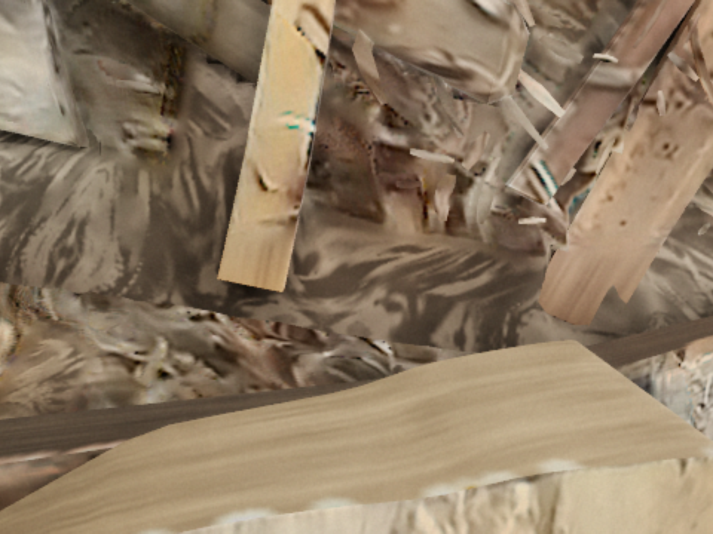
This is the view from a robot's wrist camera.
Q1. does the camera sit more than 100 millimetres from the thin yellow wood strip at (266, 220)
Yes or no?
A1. yes

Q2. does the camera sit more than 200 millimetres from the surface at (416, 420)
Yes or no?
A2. no

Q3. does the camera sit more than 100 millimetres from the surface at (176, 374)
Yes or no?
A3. yes

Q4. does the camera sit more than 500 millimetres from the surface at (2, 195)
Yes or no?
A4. no

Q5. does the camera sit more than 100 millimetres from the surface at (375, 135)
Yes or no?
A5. yes

